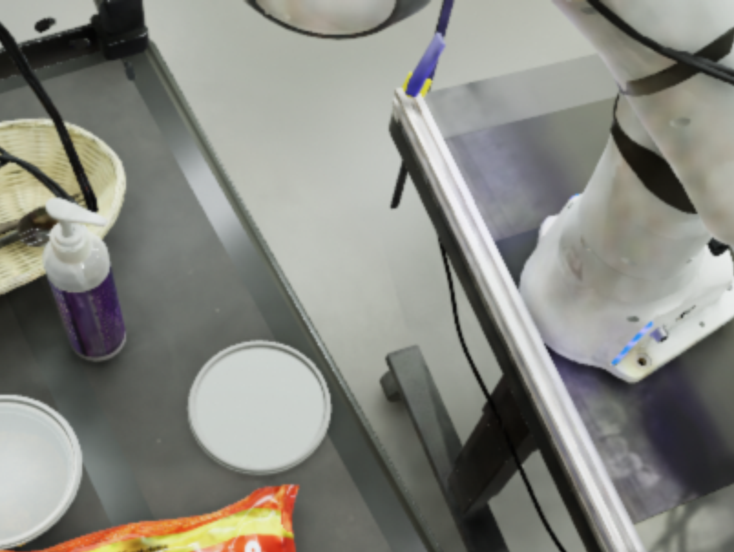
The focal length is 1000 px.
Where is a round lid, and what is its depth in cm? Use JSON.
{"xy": [263, 434], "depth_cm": 85.6}
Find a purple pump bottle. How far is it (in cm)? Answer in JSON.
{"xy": [95, 282], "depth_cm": 74.4}
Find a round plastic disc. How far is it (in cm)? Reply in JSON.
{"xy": [4, 477], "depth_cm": 76.1}
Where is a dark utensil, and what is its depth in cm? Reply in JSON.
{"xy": [37, 236], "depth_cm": 88.8}
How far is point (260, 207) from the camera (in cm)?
190.3
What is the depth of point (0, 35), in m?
0.646
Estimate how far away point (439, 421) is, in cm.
167.4
